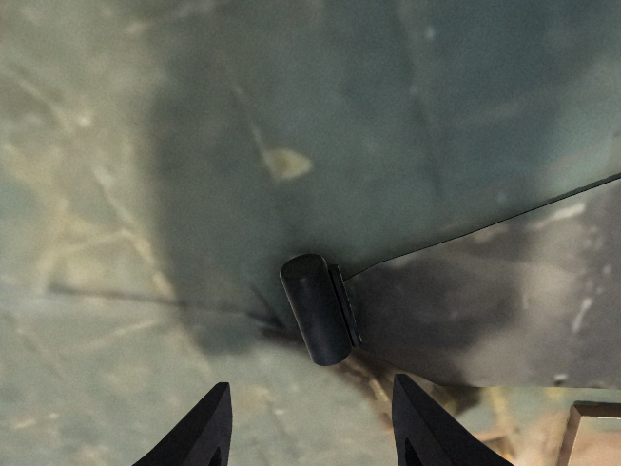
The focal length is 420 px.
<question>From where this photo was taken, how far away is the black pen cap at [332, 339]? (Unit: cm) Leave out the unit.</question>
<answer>12.5</answer>
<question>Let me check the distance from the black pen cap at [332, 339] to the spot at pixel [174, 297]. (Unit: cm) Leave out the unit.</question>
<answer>5.2</answer>
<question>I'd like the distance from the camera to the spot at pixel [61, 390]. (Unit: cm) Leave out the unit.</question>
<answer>15.0</answer>
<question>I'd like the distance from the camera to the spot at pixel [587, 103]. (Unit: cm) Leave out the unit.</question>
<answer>11.0</answer>
